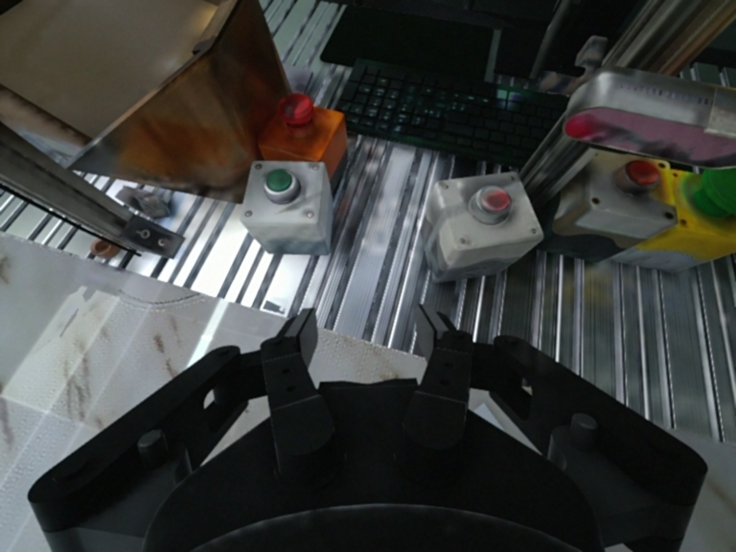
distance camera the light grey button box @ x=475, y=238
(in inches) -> ~8 in.
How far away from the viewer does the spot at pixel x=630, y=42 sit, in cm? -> ~16 cm.
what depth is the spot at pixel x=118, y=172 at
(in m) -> ~0.18 m.
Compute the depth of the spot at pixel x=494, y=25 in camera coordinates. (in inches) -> ~35 in.
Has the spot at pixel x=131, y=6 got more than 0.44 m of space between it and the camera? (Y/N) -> N.
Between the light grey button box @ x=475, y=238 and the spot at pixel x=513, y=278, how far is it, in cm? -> ~11 cm.
